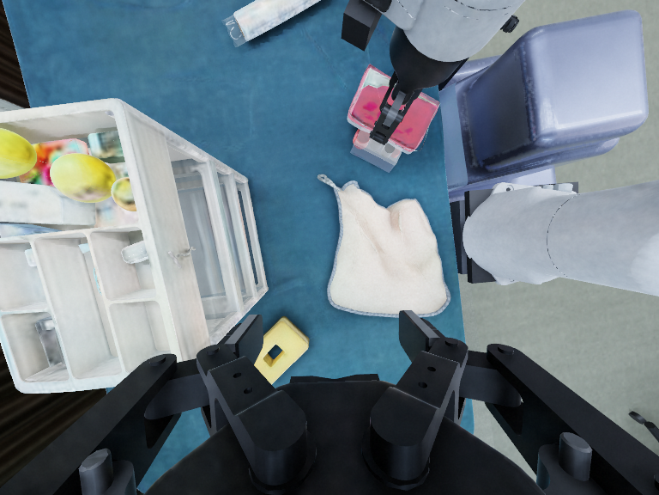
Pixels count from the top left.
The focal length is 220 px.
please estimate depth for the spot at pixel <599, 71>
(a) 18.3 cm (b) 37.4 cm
(b) 37.4 cm
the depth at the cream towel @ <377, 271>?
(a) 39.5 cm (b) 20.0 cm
(a) 39.5 cm
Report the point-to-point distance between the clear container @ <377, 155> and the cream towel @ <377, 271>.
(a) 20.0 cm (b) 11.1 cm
(a) 20.0 cm
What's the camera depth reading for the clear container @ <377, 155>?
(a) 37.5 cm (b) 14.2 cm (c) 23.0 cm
(a) 37.5 cm
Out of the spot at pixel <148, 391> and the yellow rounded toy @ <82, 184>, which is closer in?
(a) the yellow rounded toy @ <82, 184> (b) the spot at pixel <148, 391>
(b) the spot at pixel <148, 391>
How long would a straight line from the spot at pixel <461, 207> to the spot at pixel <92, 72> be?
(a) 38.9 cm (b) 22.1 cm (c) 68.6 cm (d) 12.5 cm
(c) 68.6 cm
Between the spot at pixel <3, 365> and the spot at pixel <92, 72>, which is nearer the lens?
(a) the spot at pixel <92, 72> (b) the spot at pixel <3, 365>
(a) the spot at pixel <92, 72>
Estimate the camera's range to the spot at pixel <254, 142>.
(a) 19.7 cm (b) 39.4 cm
(b) 39.4 cm
